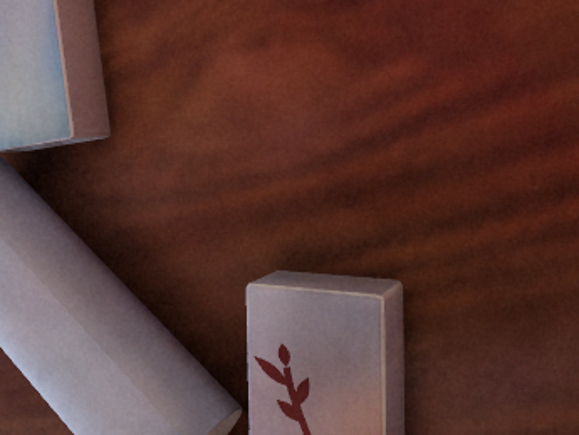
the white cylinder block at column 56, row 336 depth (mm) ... 156
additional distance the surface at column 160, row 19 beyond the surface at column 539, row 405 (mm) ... 25
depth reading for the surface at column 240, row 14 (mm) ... 158
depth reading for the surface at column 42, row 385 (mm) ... 158
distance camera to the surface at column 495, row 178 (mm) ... 139
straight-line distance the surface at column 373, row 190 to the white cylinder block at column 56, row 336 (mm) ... 75
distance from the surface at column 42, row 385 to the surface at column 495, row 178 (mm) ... 106
